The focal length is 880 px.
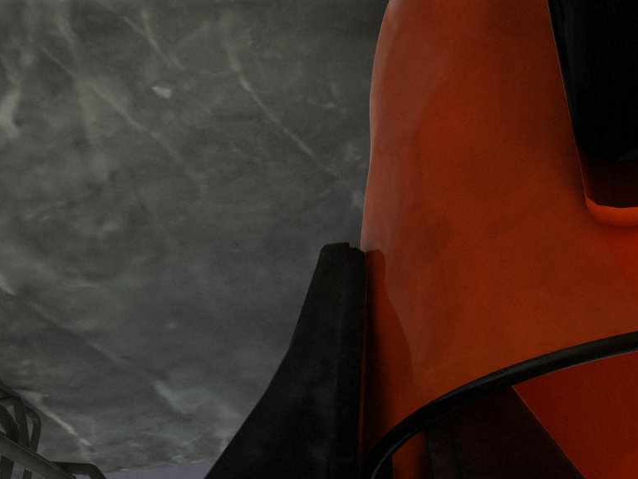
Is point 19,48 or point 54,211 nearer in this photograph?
point 19,48

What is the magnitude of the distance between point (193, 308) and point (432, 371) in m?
0.23

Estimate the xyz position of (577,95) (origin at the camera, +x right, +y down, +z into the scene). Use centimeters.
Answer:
(1.9, -1.1, 6.5)

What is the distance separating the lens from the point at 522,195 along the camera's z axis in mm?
91

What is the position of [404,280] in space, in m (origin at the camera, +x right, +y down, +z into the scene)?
(0.010, 0.005, 0.103)

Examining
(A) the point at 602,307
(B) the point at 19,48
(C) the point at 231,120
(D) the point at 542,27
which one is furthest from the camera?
(C) the point at 231,120

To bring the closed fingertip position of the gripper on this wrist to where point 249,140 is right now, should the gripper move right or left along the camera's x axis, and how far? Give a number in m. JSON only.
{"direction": "left", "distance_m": 0.027}

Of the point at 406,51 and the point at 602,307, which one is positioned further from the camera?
the point at 406,51

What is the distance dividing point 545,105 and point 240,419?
1.054 ft

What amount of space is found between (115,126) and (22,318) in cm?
11.7

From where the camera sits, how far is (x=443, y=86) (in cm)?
11.1

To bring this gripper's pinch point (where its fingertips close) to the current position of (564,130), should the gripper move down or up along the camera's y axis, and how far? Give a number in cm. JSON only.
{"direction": "up", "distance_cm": 2.2}

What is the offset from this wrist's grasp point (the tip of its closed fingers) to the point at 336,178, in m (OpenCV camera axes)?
(-0.003, -0.029, 0.123)

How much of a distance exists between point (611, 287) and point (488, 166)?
0.90 inches

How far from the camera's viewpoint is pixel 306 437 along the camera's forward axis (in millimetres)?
91

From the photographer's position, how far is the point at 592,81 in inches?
2.52

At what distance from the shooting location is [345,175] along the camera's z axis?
0.834ft

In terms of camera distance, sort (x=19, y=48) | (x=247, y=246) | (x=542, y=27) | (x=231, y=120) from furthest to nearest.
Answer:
(x=247, y=246), (x=231, y=120), (x=19, y=48), (x=542, y=27)

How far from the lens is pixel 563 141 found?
0.298 ft

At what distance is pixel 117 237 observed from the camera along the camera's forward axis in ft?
0.92

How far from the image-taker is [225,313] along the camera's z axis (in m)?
0.32

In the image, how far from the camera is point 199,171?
25.3cm

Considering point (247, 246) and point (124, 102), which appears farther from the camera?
point (247, 246)

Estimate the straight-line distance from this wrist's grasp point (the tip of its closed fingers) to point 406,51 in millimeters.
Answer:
38

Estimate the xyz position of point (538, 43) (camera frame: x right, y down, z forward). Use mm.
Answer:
(25, -23, 101)

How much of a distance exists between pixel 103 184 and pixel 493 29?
0.566ft

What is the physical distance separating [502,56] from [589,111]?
1.60 inches
